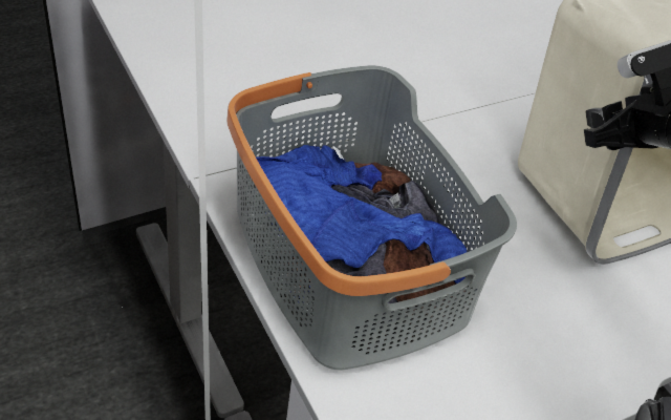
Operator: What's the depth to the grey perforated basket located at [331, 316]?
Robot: 97.6 cm
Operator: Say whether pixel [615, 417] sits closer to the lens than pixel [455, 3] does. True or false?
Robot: true
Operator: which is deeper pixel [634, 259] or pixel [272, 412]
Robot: pixel [272, 412]
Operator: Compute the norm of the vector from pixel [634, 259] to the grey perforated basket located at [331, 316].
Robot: 53.6 cm
